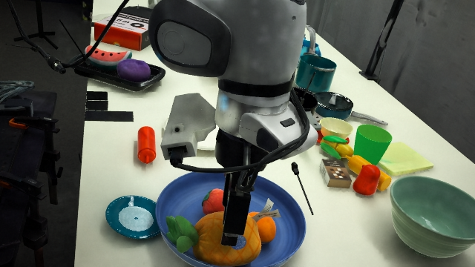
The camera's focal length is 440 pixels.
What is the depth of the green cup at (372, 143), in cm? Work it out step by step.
Real size ≈ 7.0 cm
Opposite edges: (355, 135), (385, 150)
Apparent size = √((385 - 355)² + (150 - 135)²) = 34 px
Distance = focal length · real size / apparent size = 440 · 7.0 / 34 = 90.6 cm
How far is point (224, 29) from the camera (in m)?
0.47
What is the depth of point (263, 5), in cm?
44.9
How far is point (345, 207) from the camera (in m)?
0.85
